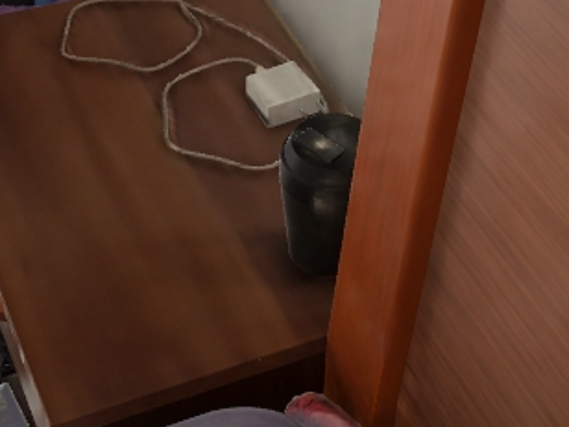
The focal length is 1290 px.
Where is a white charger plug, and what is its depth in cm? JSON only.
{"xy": [290, 91], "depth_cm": 126.4}
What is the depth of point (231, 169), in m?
1.21
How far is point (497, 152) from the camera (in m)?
0.80
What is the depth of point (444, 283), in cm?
89.6
